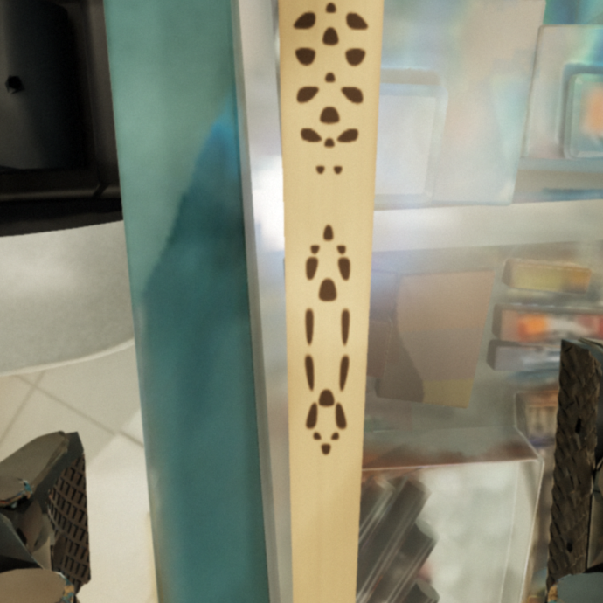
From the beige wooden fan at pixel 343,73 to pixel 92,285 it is 64.7 cm.
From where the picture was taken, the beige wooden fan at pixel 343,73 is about 15.9 cm away.
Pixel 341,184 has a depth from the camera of 16.2 cm.
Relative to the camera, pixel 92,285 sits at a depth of 77.0 cm.
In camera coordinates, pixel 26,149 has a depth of 84.1 cm.
